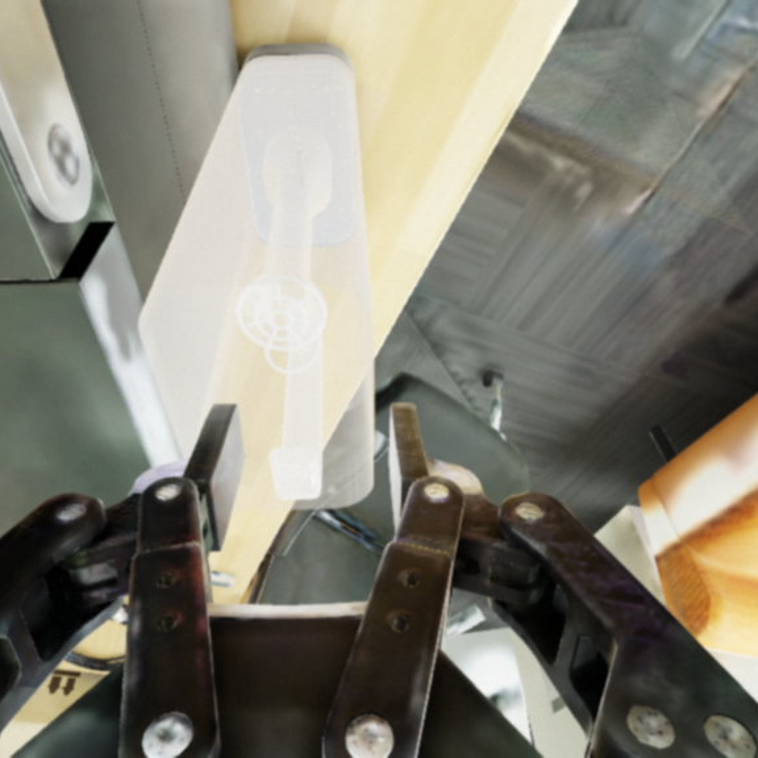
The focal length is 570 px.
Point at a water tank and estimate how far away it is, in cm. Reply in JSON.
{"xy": [246, 236], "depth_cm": 19.7}
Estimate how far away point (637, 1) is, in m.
1.007
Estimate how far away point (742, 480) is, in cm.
139.5
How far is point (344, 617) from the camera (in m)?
0.097
